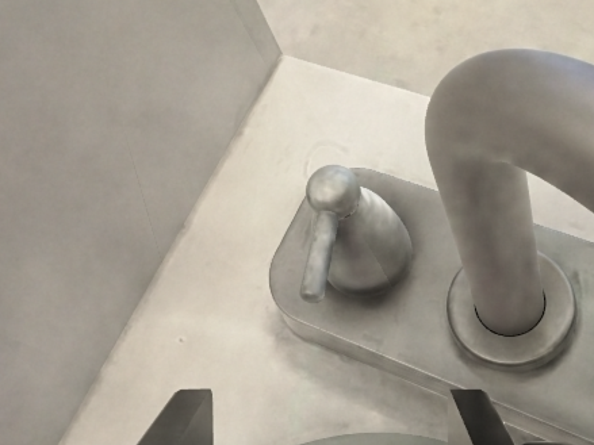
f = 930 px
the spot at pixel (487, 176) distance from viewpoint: 0.180 m.
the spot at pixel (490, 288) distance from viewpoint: 0.235 m.
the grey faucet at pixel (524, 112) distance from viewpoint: 0.138 m.
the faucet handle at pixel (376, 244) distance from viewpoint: 0.269 m.
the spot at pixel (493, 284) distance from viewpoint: 0.232 m.
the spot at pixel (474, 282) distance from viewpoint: 0.238 m.
